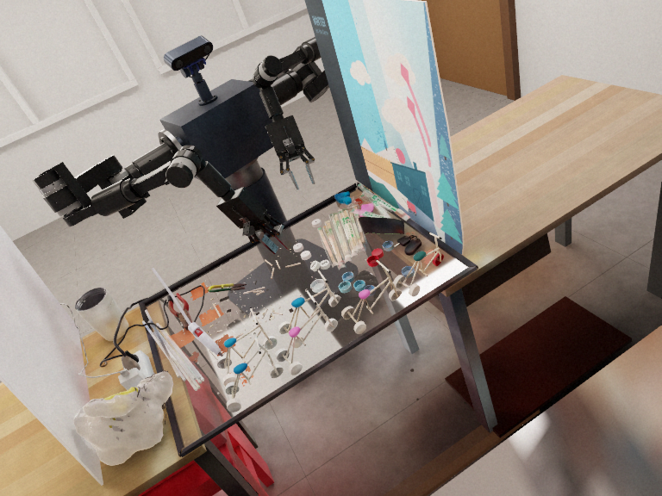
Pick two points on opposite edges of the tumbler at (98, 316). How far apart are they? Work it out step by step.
Actual size ≈ 8.9 cm
Edge pixels: (90, 325), (114, 301)
Size in pixels = √((114 - 90)² + (325 - 301)²) = 34 px
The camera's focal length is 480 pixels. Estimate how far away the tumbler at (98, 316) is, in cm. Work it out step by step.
Distance from the camera = focal length · actual size / size in pixels = 480 · 8.9 / 34 = 125.6 cm
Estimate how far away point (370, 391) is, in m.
1.925
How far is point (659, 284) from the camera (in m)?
1.821
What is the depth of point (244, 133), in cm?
163.4
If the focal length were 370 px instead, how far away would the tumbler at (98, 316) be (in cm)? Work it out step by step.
Distance from the camera = focal length · actual size / size in pixels = 370 · 8.9 / 34 = 96.9 cm
